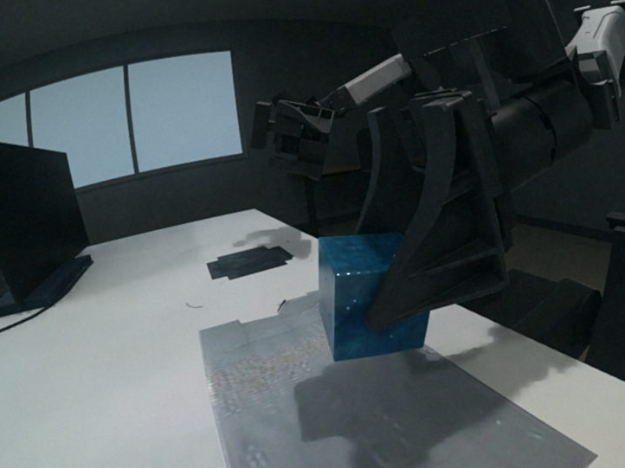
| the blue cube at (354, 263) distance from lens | 6.7 inches. |
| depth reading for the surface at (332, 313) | 6.7 inches. |
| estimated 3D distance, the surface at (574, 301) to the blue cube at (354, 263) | 26.6 inches. |
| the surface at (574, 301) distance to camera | 20.9 inches. |
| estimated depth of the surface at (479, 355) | 9.1 inches. |
